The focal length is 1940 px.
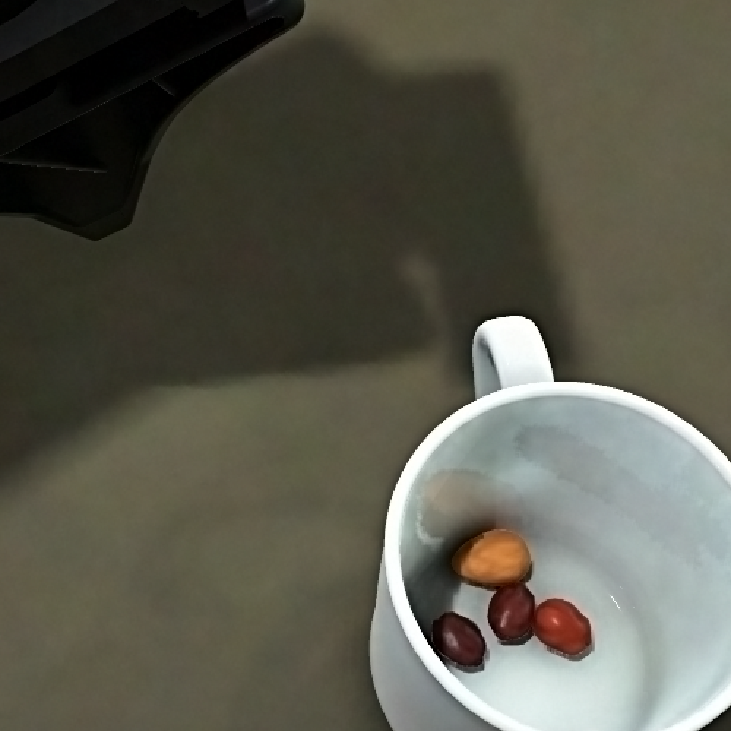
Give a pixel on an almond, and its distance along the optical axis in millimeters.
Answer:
(499, 554), 496 millimeters

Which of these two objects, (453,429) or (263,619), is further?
(263,619)

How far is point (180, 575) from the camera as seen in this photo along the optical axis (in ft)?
1.636

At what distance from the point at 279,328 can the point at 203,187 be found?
4.9cm

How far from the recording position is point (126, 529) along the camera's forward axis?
1.648ft

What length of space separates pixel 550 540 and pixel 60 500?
0.420ft

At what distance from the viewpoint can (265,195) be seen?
557 millimetres

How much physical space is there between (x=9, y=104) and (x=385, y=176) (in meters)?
0.184

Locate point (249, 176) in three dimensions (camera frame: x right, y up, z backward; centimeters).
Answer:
(-3.3, 5.4, -55.9)

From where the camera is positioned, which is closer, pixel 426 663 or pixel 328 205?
pixel 426 663

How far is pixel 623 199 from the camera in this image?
1.884 ft

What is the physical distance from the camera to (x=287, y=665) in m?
0.492

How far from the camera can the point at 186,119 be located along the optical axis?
0.565m

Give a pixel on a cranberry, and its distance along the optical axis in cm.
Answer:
(503, 610), 49.2 cm

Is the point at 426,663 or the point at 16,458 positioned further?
the point at 16,458

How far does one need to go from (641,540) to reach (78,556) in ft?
0.470

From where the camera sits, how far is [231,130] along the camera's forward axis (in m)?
0.565

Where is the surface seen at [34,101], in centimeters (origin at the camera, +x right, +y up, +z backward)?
(-6.7, 5.4, -39.6)

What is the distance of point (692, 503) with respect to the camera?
1.529 ft
